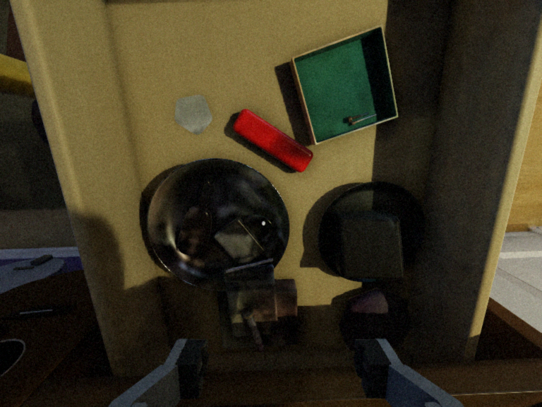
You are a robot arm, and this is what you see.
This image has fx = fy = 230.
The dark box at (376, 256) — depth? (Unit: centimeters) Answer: I'd estimate 20.5 cm.
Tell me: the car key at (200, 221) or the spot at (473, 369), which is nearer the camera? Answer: The spot at (473, 369) is nearer the lens.
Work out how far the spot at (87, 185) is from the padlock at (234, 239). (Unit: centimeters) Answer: About 12.2 cm.
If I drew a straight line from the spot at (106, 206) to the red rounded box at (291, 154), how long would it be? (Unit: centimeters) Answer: approx 15.1 cm
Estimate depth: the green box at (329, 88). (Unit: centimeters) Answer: Its depth is about 20.0 cm.
